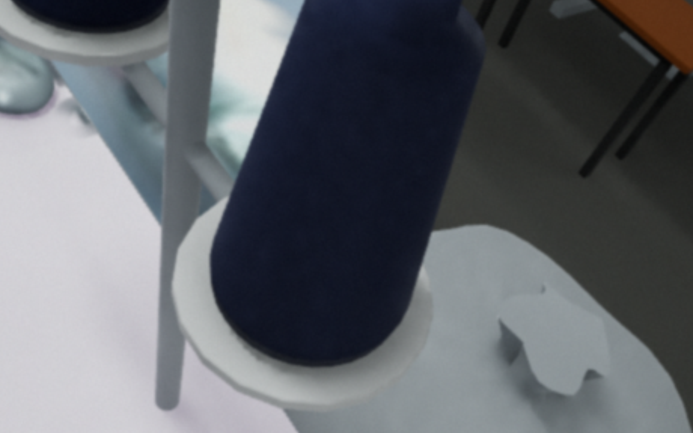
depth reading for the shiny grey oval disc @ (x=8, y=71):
584 mm
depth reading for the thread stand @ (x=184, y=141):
267 mm
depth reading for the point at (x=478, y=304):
682 mm
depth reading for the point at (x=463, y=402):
608 mm
